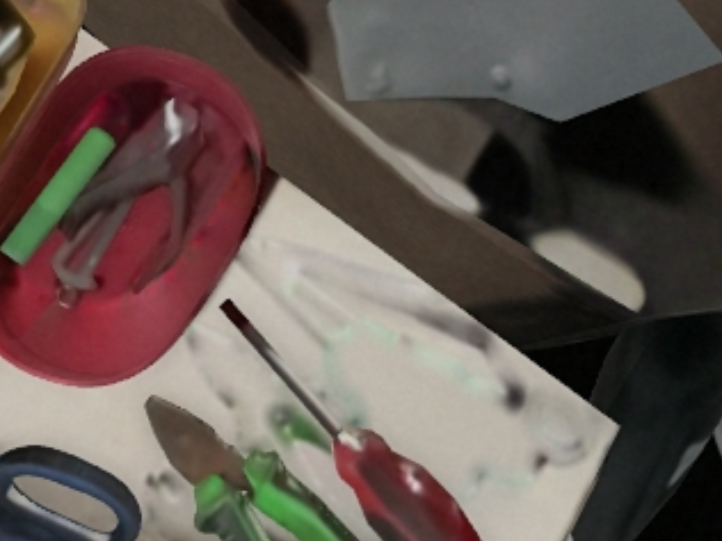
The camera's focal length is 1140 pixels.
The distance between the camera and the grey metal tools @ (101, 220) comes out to 610 mm.
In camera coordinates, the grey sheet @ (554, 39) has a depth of 688 mm.
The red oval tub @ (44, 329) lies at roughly 606 mm from the camera.
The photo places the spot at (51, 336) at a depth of 606 mm.
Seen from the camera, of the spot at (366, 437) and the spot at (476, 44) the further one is the spot at (476, 44).
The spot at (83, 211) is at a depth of 611 mm.
